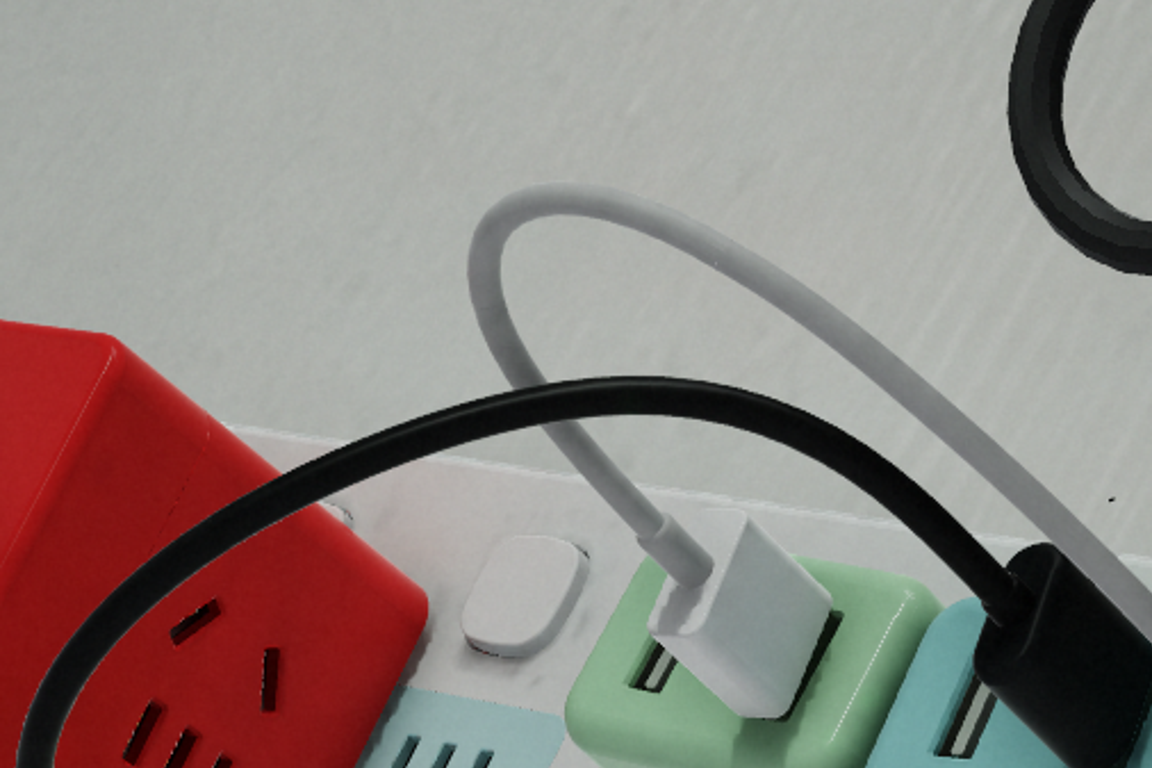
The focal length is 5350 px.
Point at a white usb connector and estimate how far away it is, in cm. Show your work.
Pixel: (743, 611)
Opposite edges: (691, 671), (794, 560)
Apparent size = sqrt((794 - 691)^2 + (671 - 560)^2) = 151 px
Actual size: about 1.5 cm
Distance = focal length * actual size / apparent size = 5350 * 1.5 / 151 = 53.1 cm
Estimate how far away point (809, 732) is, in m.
0.53
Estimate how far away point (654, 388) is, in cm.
48.2
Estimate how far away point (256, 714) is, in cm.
62.0
